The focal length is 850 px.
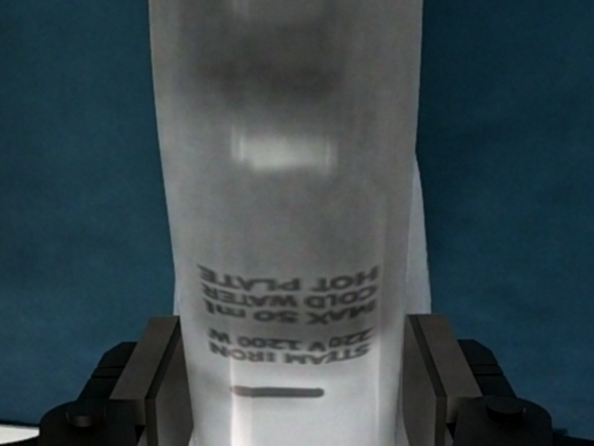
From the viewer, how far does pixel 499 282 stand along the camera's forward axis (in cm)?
27.1

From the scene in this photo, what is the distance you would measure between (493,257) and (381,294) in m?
0.17

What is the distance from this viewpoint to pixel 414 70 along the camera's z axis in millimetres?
84

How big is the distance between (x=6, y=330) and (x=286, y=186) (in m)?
0.23

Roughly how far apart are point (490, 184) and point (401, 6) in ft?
0.57

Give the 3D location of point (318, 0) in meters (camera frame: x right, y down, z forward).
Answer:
(0.002, -0.020, 0.076)

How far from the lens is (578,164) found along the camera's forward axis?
24.2 cm

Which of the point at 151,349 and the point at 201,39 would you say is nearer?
the point at 201,39

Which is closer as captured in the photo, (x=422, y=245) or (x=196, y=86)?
(x=196, y=86)

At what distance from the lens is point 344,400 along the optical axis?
115mm

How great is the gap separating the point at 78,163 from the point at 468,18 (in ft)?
0.38

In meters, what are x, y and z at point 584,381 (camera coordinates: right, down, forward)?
(0.102, 0.056, 0.298)

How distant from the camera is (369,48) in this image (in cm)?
7.9

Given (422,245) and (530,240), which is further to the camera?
(530,240)

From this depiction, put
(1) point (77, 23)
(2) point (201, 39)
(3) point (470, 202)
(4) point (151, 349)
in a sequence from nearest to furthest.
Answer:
1. (2) point (201, 39)
2. (4) point (151, 349)
3. (1) point (77, 23)
4. (3) point (470, 202)

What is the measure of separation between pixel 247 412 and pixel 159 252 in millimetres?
157

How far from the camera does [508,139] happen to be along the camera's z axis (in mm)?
238

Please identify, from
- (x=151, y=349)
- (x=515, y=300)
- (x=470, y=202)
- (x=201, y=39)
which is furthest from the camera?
(x=515, y=300)

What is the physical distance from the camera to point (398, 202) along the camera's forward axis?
9.2 centimetres

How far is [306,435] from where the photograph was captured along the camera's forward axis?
121 mm

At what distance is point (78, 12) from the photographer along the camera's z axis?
21.9 centimetres

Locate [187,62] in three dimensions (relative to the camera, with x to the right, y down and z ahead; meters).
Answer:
(-0.010, -0.015, 0.080)

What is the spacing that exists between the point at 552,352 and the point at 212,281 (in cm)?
21.9
